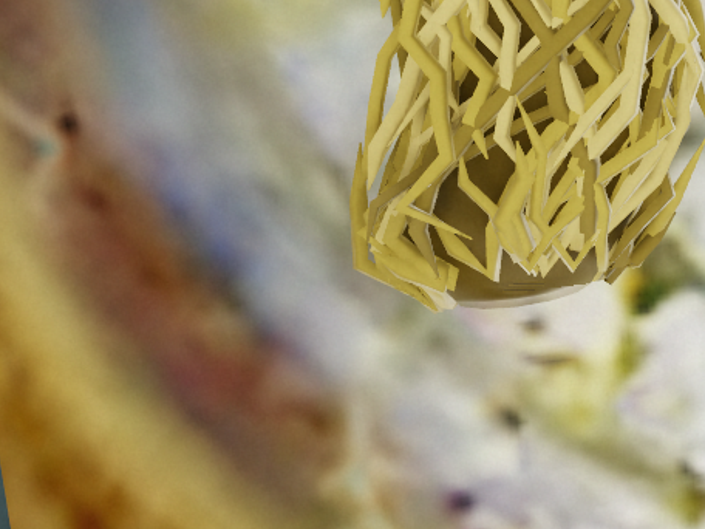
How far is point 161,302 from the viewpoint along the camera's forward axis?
260 millimetres

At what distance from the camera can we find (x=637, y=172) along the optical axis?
0.793 feet

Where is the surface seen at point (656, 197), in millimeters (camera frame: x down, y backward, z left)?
(-9, -247, -41)

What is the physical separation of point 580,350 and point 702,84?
4.6 cm

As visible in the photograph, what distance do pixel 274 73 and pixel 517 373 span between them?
0.058 meters

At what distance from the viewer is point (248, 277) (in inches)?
10.35

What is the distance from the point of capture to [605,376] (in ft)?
0.887

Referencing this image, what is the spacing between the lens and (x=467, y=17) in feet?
0.760

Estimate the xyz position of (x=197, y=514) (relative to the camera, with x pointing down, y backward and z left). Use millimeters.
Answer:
(35, -261, 22)

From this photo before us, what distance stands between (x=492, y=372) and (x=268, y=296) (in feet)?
0.116

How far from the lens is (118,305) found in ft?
0.841

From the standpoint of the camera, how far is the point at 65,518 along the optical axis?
245 millimetres

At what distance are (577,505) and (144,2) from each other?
0.100 metres

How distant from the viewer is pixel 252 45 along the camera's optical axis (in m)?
0.250

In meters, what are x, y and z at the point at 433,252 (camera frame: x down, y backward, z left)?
(-0.002, -0.246, -0.011)

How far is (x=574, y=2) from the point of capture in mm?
228
